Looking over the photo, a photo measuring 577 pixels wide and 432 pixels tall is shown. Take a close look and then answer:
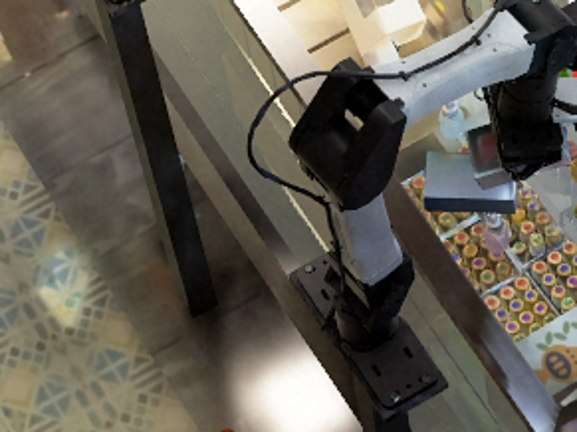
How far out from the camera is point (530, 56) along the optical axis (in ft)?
11.253

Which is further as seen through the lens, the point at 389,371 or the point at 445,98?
the point at 389,371

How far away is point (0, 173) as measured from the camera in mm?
4983

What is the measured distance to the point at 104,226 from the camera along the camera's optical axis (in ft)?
16.150

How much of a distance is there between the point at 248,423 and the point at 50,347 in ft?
1.027

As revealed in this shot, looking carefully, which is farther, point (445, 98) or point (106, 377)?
point (106, 377)

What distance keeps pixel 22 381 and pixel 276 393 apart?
36.3cm

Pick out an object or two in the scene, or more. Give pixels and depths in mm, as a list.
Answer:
- white carton (373,16): 3897 mm

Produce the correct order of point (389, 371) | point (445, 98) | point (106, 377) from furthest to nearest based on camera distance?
point (106, 377), point (389, 371), point (445, 98)

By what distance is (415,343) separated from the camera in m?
3.702

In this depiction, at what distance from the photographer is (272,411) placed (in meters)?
4.754

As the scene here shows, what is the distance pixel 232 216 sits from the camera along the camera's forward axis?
481.3cm

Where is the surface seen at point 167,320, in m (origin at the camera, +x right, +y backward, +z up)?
(-0.172, -4.840, -0.148)

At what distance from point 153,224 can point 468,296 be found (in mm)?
1243

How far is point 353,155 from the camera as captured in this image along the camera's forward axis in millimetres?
3347

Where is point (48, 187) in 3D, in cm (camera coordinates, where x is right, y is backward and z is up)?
(-35.0, -496.4, 4.2)

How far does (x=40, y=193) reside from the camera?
4960 millimetres

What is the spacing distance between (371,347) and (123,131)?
136.8cm
